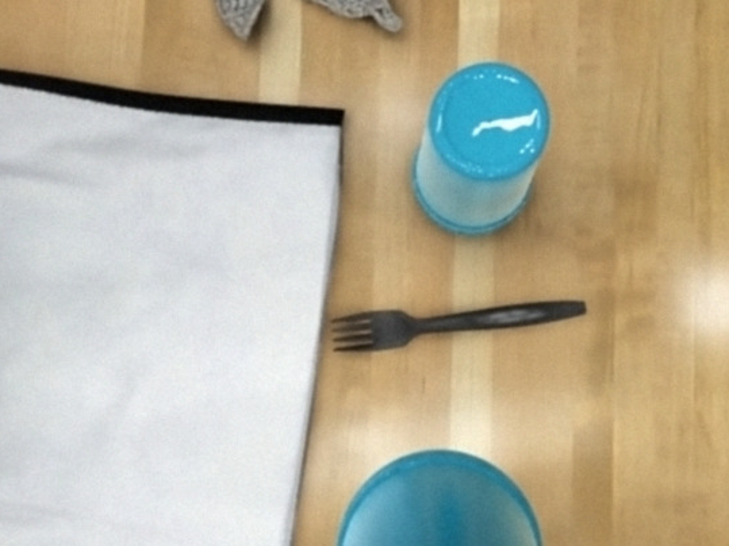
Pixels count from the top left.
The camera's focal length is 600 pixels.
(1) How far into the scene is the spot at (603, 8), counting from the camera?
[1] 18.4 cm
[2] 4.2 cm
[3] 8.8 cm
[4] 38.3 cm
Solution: 4
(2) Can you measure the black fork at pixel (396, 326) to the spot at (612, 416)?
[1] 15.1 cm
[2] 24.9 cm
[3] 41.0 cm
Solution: 1
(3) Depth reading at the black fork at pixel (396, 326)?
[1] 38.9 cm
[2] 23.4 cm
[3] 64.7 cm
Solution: 1
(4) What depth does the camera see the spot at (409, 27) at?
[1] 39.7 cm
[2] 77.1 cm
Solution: 1
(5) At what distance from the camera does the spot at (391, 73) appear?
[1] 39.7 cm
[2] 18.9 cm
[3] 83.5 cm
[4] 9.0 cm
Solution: 1
